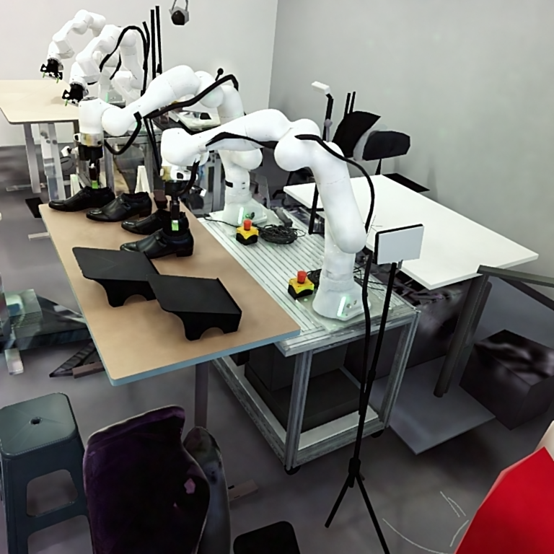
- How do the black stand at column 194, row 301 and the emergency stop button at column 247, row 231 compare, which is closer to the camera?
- The black stand.
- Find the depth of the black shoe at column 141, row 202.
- 2.16 meters.
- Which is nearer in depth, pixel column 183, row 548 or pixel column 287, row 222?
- Pixel column 183, row 548.
